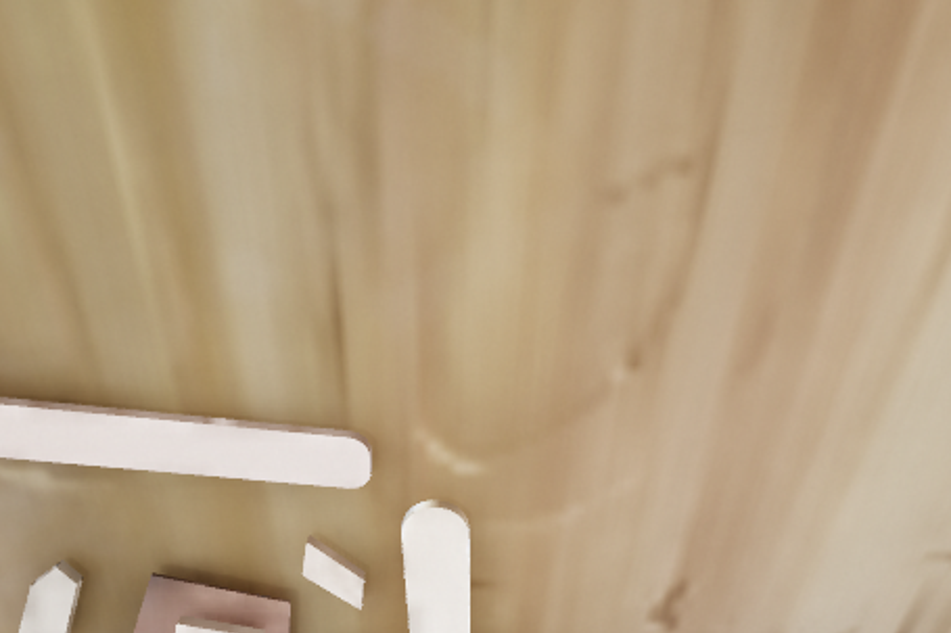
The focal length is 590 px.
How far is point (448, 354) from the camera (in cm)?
7.5
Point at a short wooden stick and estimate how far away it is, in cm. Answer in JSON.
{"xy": [172, 433], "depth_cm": 7.7}
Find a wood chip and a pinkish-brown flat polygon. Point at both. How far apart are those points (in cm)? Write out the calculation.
Wood chip: at (348, 577), depth ≈ 8.9 cm
Pinkish-brown flat polygon: at (170, 590), depth ≈ 9.0 cm
Offset in the image plane ≈ 2.7 cm
Depth offset = 9.0 - 8.9 = 0.1 cm
Distance = √(offset in the image plane² + depth offset²) = √(2.7² + 0.1²) = 2.7 cm
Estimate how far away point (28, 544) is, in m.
0.088
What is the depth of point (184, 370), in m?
0.075
